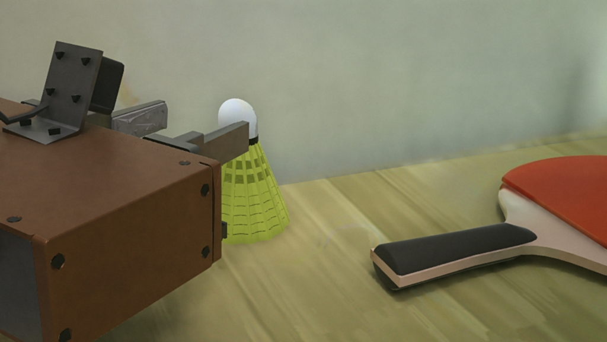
| farther item, the red ping pong paddle at (557, 199) vs pixel (145, 113) | The red ping pong paddle at (557, 199) |
| farther item, pixel (284, 309) vs pixel (245, 222) | Pixel (245, 222) |
| farther item, pixel (36, 165) vs pixel (67, 257) | Pixel (36, 165) |
| farther item, pixel (318, 222) vs pixel (415, 309) | Pixel (318, 222) |
| straight-line distance the red ping pong paddle at (557, 199) to pixel (36, 165) | 31.4 centimetres |
